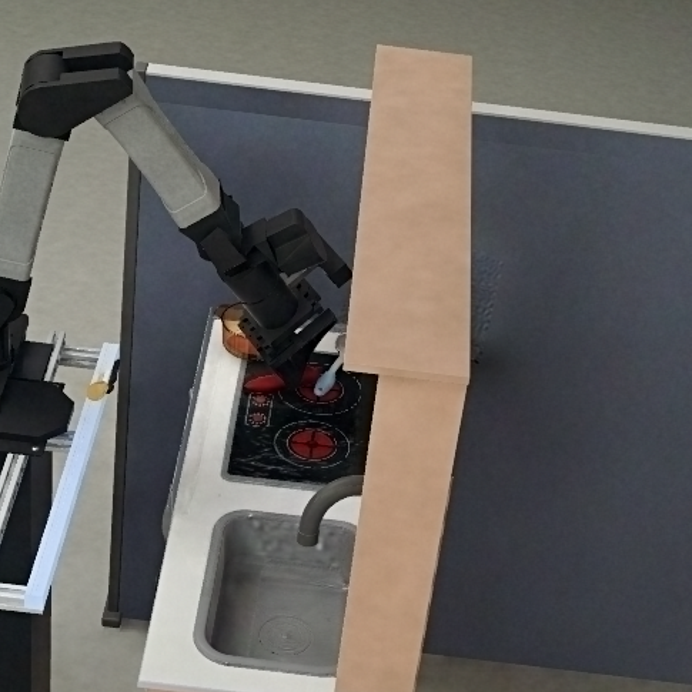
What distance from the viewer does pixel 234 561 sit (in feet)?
6.85

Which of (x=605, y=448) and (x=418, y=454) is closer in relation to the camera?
(x=418, y=454)

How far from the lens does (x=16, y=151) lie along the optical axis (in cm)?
197.6

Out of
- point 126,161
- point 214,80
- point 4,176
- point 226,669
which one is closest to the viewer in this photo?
point 226,669

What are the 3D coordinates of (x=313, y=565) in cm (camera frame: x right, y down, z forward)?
(-3.8, 25.6, 209.2)

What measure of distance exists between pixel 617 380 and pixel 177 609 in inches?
35.13

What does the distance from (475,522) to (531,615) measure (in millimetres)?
200

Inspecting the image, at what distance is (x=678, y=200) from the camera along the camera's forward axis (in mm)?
2420

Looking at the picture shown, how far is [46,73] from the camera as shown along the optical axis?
1937 mm

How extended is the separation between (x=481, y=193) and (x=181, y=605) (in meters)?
0.78

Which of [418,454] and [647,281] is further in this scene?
[647,281]

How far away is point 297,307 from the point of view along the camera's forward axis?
7.122ft

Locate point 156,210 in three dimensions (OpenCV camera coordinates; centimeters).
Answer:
(-26.1, -18.7, 247.0)

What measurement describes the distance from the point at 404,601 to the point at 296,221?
514 millimetres

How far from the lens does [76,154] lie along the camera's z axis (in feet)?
13.19

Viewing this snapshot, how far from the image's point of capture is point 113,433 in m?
3.24

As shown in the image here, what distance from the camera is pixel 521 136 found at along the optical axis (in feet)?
7.82
